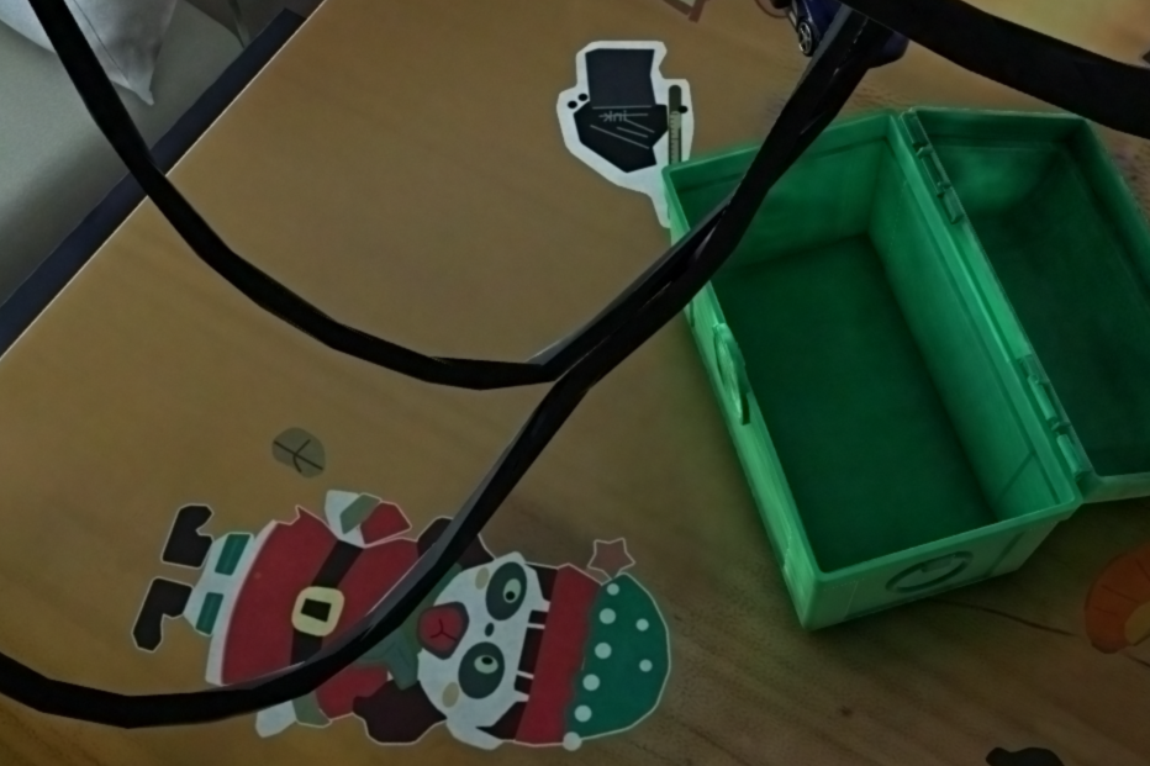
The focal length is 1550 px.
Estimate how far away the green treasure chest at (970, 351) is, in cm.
48.4
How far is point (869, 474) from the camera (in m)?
0.486
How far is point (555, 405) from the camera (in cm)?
29.0
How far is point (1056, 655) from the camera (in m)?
0.458
